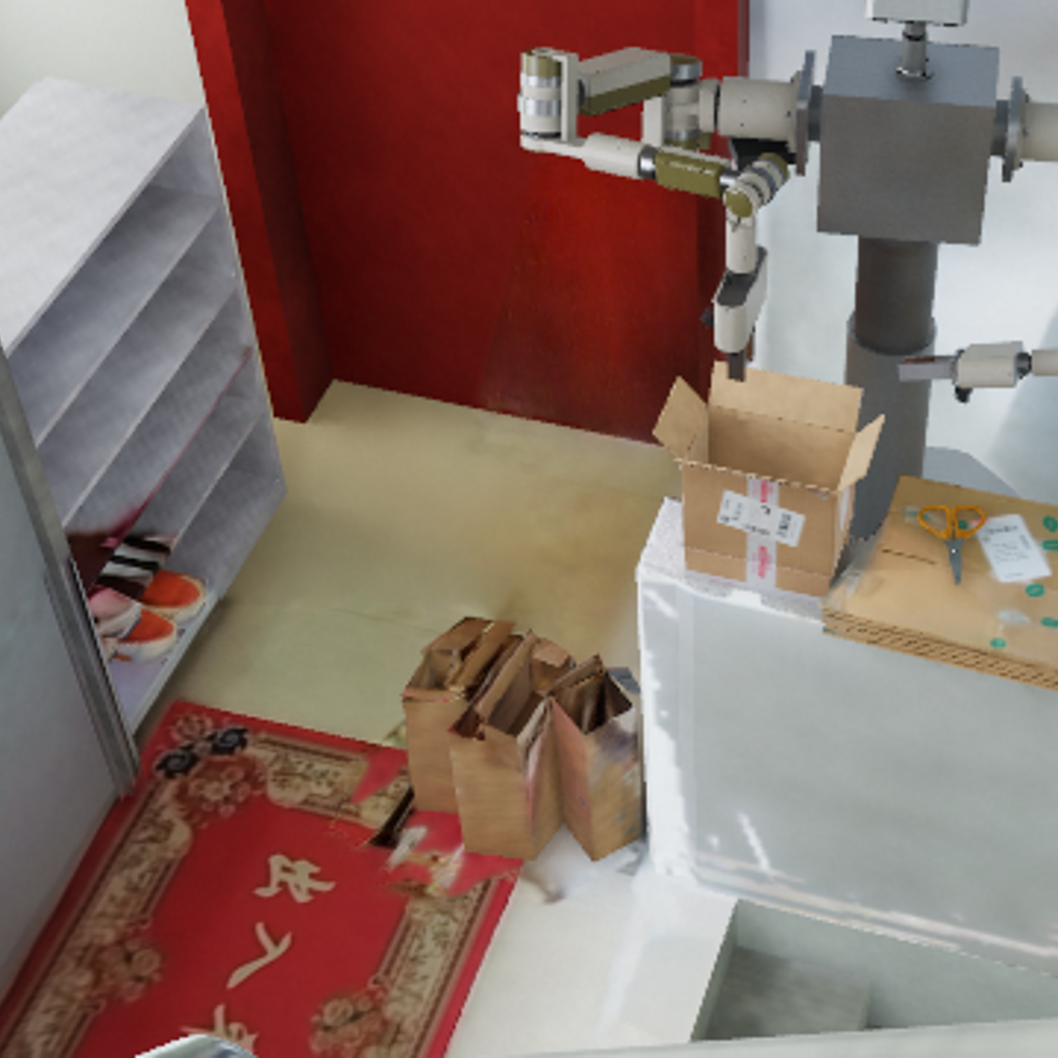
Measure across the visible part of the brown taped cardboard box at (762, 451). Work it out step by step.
Real size ≈ 35.6 cm
Opposite edges: (735, 587), (779, 373)
Size in pixels = sqrt((779 - 735)^2 + (587 - 373)^2) = 218 px
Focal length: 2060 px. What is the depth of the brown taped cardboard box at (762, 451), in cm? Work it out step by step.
Distance from the camera = focal length * real size / size in pixels = 2060 * 35.6 / 218 = 336.4 cm
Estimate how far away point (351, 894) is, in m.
3.889
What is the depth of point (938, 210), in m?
3.299
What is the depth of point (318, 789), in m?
4.059
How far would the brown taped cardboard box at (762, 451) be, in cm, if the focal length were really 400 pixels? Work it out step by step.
Distance from the camera = focal length * real size / size in pixels = 400 * 35.6 / 218 = 65.3 cm
